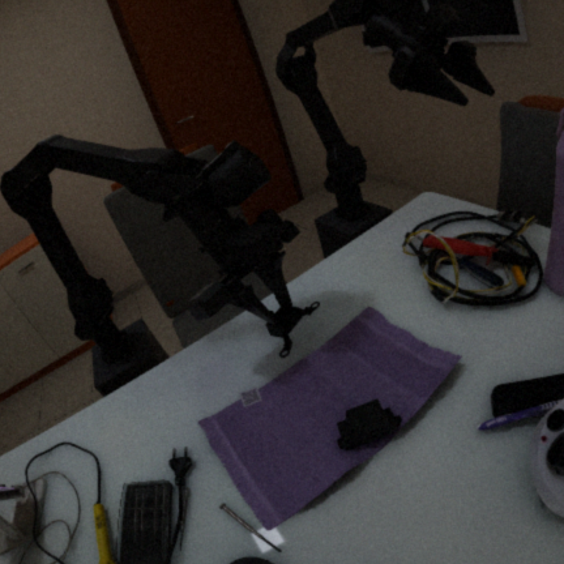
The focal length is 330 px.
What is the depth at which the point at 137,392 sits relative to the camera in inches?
20.11

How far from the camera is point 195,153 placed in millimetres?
1039

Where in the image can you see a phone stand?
(9, 537)

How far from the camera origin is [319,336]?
20.08 inches

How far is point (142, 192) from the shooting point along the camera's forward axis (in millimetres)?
378

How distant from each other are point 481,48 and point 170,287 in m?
1.99

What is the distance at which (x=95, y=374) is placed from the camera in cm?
57.7

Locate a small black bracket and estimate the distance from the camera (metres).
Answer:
(291, 317), 0.465 metres

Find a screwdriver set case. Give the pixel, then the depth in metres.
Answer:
(141,552), 0.271 metres

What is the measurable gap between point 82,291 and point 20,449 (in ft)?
1.17

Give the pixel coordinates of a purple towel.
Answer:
[276, 475]

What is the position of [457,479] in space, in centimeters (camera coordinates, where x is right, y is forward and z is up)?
(18.9, 27.7, -21.2)

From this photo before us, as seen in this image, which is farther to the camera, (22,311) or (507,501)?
(22,311)

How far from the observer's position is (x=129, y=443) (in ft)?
1.40

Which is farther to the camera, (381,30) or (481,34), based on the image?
(481,34)

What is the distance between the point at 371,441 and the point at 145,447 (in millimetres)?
315

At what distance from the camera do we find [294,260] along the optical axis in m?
2.13

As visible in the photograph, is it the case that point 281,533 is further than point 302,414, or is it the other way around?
point 302,414

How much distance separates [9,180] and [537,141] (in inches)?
40.00

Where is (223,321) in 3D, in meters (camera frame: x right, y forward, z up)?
(-0.191, 1.077, -0.132)

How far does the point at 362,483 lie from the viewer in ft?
1.02
